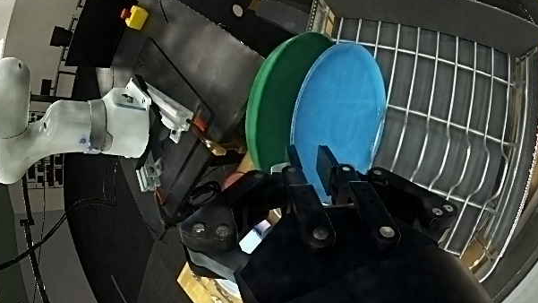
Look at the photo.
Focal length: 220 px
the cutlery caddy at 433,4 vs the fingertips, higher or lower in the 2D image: higher
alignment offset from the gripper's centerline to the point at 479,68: right by 10.6 inches; up by 3.9 inches
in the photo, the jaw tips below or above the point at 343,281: above
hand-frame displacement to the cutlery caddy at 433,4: right by 6.1 inches; up by 6.1 inches; forward by 2.0 inches
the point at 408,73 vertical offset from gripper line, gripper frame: up by 2.7 inches
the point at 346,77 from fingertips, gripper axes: right by 2.2 inches; up by 2.2 inches; forward by 3.0 inches
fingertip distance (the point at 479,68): 11.6 inches
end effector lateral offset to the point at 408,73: right by 6.9 inches
